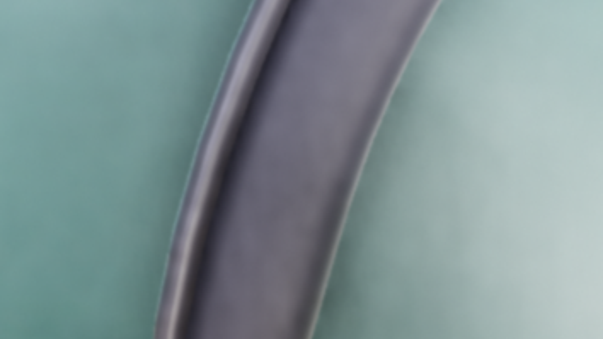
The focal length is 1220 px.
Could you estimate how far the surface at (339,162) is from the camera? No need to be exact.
0.09 meters
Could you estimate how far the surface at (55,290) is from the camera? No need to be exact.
0.12 meters
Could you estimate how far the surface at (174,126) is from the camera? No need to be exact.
0.11 meters
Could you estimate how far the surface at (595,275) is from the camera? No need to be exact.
0.12 meters
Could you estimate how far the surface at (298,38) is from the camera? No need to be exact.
0.09 meters
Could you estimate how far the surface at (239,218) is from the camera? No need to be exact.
0.09 meters
